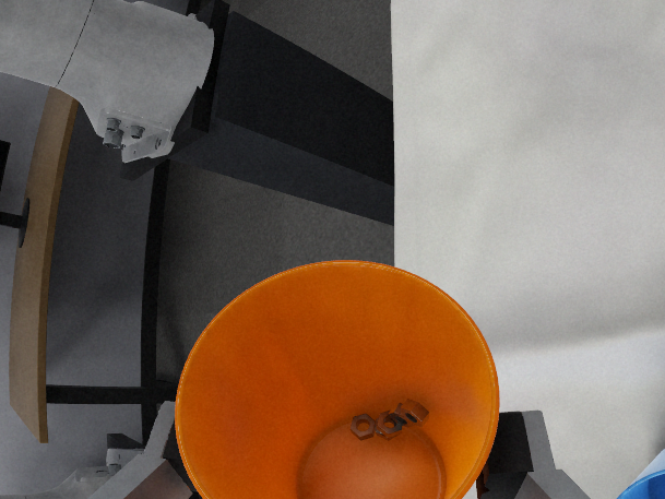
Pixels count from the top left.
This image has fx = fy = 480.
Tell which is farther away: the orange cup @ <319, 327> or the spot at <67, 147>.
Comparing the orange cup @ <319, 327> with the spot at <67, 147>, the object at greater depth is the spot at <67, 147>.
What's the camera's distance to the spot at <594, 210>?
Along the camera's viewing axis, the spot at <594, 210> is 23.5 centimeters out.
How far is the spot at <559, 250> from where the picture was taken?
The distance from the camera to the spot at <559, 250> is 24.7 centimeters.
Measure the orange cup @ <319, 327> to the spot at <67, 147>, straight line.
Taking depth into account, the orange cup @ <319, 327> and the spot at <67, 147> are 148.9 centimeters apart.
